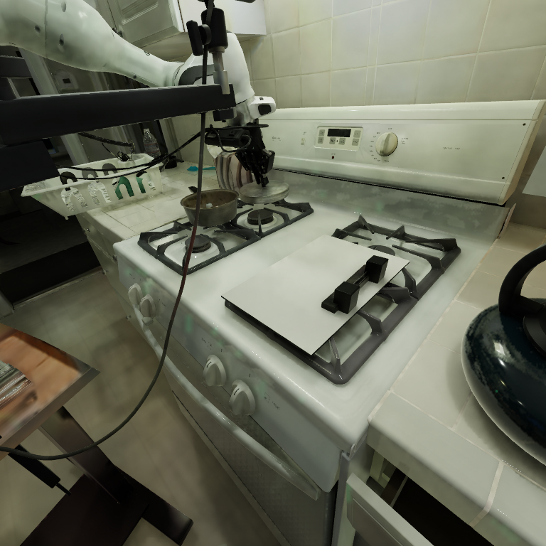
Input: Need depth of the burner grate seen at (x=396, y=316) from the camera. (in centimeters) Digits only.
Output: 44.9
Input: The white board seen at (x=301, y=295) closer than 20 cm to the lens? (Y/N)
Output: N.
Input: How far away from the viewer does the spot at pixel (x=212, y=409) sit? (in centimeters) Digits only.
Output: 51.0
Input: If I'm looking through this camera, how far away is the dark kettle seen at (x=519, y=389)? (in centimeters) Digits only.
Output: 25.8
